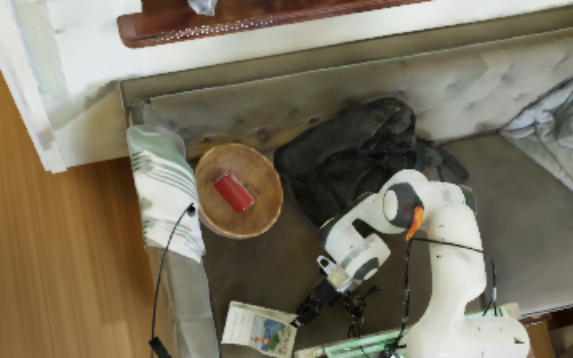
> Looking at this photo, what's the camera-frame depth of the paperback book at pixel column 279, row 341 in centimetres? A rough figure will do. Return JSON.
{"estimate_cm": 240}
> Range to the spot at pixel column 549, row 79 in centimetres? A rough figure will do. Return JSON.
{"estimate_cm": 263}
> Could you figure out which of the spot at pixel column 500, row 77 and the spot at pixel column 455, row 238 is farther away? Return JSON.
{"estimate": "spot at pixel column 500, row 77"}
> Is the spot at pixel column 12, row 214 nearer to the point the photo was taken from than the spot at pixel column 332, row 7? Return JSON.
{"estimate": false}
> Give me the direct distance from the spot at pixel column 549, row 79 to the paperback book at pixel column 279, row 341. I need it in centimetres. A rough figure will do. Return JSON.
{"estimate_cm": 114}
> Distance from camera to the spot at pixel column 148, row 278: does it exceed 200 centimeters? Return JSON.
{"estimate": true}
